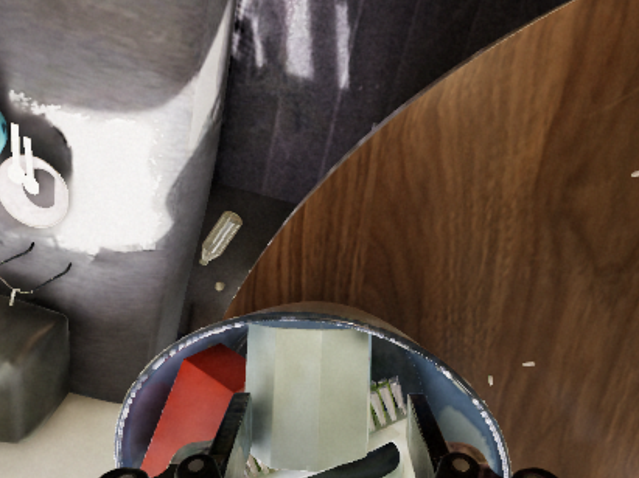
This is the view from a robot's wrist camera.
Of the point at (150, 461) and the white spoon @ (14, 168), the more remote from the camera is the white spoon @ (14, 168).
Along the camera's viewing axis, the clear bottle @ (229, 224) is 130.4 cm out.
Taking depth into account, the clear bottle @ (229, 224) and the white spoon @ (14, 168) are 55.5 cm apart.
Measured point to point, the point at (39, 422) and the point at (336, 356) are 118.4 cm apart.
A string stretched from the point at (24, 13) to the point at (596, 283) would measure 104.6 cm.
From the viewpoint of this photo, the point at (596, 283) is 20.7 cm away.
